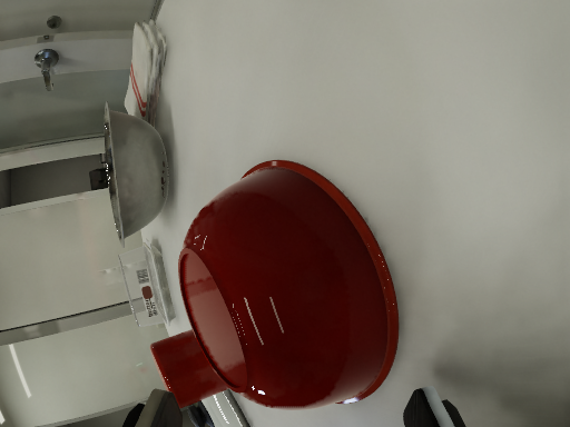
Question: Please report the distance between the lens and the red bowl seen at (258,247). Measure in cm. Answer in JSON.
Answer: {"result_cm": 11.4}

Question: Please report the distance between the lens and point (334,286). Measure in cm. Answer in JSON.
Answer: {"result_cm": 10.7}

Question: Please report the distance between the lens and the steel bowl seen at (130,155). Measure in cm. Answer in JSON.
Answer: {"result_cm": 28.2}

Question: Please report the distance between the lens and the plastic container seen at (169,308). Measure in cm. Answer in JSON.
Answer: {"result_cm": 49.8}

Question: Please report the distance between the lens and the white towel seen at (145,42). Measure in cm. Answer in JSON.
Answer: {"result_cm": 29.6}

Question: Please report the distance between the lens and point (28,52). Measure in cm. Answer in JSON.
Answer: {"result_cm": 54.7}

